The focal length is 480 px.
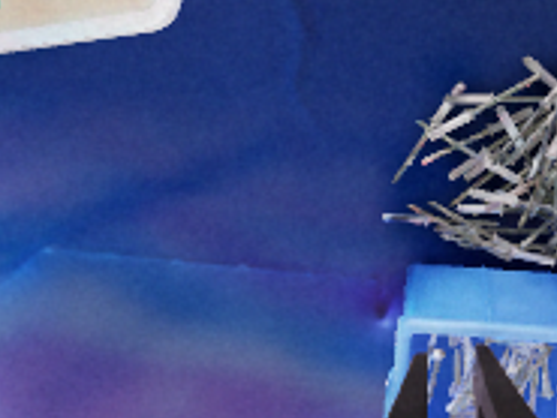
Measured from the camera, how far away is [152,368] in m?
0.250

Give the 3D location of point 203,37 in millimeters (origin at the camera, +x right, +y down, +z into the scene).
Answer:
(-22, -64, 192)

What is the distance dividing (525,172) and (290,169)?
9.2 cm

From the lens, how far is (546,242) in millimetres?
172

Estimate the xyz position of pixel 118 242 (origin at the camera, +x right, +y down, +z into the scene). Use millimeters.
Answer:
(-58, 13, 232)

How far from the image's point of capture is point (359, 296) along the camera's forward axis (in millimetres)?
206

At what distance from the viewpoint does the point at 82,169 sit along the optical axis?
0.226 m

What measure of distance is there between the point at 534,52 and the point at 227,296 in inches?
6.35

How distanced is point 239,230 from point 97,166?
0.060 metres

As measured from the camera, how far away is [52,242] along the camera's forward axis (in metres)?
0.242

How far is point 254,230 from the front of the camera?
8.31 inches

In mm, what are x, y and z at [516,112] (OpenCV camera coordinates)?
(90, -36, 161)

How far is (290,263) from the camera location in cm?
21.1

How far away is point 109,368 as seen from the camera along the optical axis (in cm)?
25.7

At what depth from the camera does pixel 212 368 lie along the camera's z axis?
24.1cm
